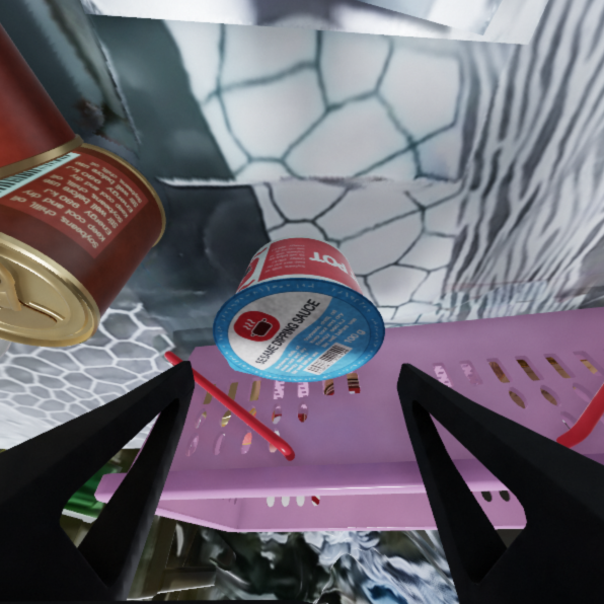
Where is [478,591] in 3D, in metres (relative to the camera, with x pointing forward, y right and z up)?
(0.070, 0.045, -0.074)

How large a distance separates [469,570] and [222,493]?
100 millimetres

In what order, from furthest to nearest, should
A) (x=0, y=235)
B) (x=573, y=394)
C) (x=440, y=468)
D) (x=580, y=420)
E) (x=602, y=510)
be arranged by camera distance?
(x=573, y=394), (x=580, y=420), (x=440, y=468), (x=0, y=235), (x=602, y=510)

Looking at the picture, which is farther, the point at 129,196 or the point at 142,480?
the point at 129,196

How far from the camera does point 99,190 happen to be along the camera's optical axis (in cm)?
9.6

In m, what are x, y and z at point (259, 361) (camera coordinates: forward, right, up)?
(0.141, -0.022, -0.032)

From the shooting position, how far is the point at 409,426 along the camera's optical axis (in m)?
0.105

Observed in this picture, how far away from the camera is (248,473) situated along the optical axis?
0.129 m

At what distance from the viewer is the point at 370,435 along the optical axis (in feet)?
0.463

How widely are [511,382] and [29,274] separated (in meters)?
0.218

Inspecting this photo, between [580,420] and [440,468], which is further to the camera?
[580,420]

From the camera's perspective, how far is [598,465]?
54mm

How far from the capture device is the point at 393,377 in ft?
0.538

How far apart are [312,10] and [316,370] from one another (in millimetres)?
145

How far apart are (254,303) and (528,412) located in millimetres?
150

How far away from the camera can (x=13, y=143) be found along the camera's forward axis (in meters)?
0.073

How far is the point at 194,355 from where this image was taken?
206 millimetres

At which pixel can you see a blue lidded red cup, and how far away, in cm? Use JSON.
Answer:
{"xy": [275, 330], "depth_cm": 12.2}
